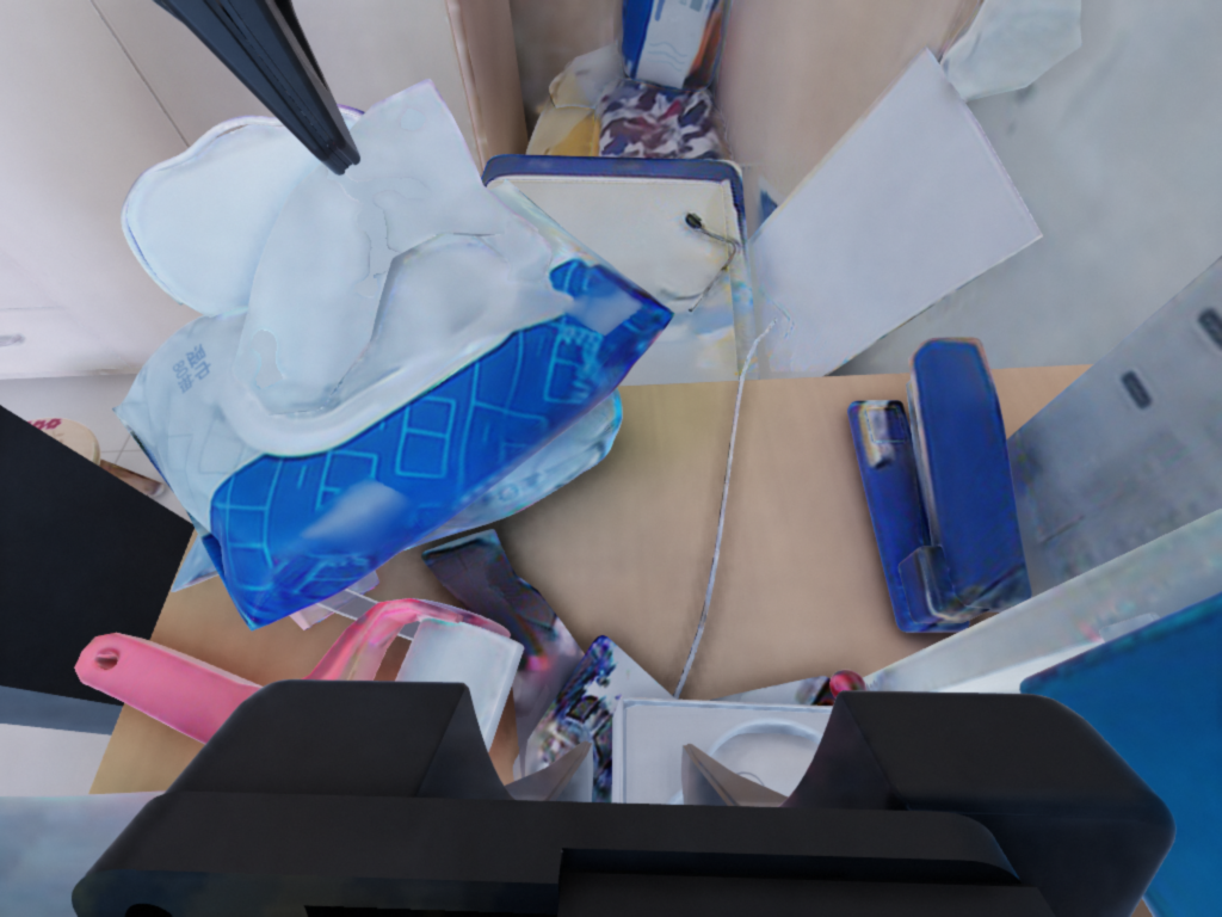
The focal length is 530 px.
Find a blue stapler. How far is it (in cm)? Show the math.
Position in the image: (925, 475)
Endpoints: (911, 352), (969, 624)
Span in pixels = √((969 − 911)² + (624 − 352)²) = 278 px
Real span ≈ 12.5 cm
Distance = focal length × real span / span in pixels = 530 × 12.5 / 278 = 23.8 cm
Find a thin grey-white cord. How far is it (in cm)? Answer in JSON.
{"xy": [680, 685], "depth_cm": 20.9}
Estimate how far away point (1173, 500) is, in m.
0.176
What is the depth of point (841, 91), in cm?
53.3
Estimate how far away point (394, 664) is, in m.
0.228
